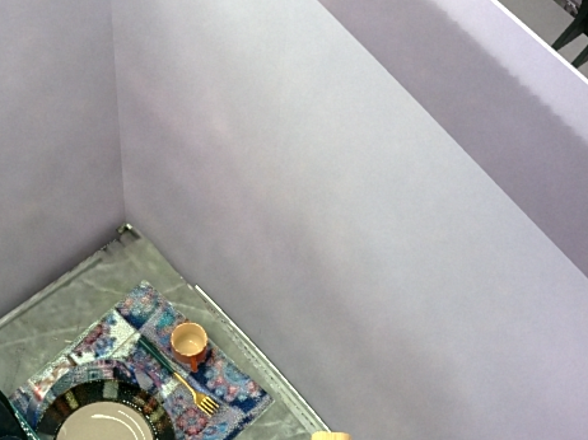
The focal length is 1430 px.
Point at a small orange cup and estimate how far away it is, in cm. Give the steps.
Position in the image: (190, 346)
Endpoints: (179, 361), (198, 324)
Size in the image = √((198 − 179)² + (361 − 324)²) = 42 px
Physical size ≈ 6.8 cm
Depth = focal length × physical size ÷ size in the image = 1430 × 6.8 ÷ 42 = 231.5 cm
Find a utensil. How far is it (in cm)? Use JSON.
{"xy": [201, 399], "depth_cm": 233.6}
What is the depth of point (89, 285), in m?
2.455
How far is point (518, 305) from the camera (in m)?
1.485
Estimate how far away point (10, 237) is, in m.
2.283
